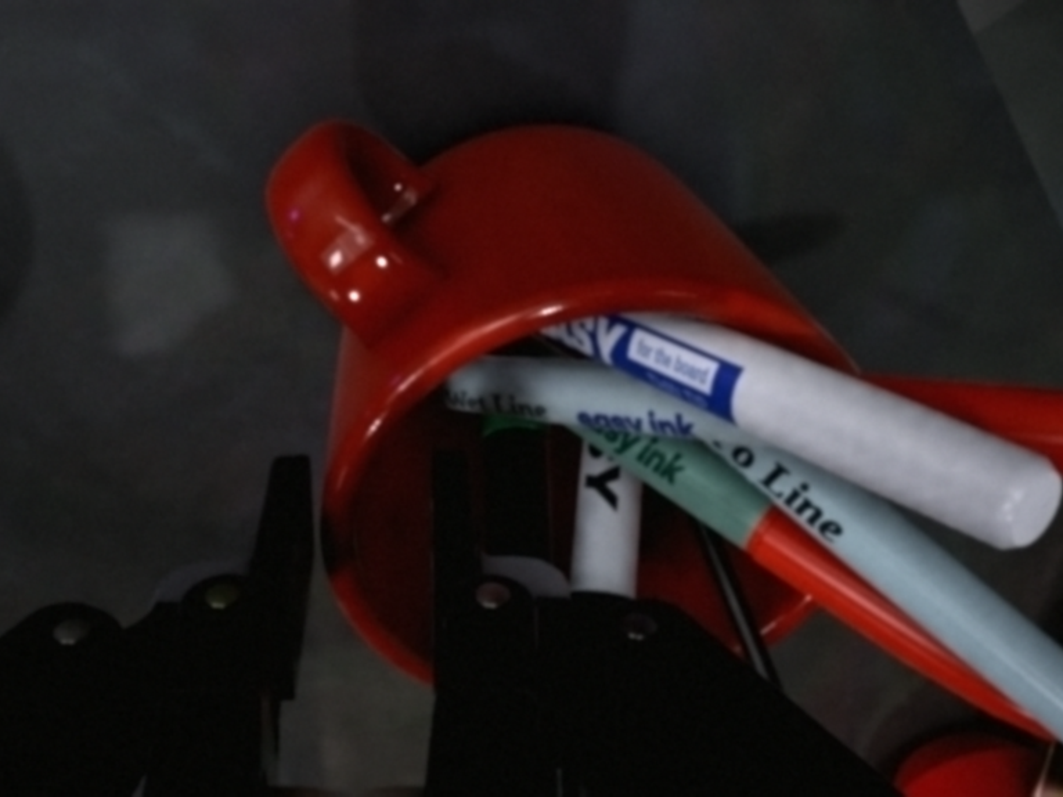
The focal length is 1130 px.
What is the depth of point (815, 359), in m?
0.168
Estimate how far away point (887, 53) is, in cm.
22.6
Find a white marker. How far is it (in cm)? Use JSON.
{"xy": [951, 594], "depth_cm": 16.6}
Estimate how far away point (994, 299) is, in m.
0.264
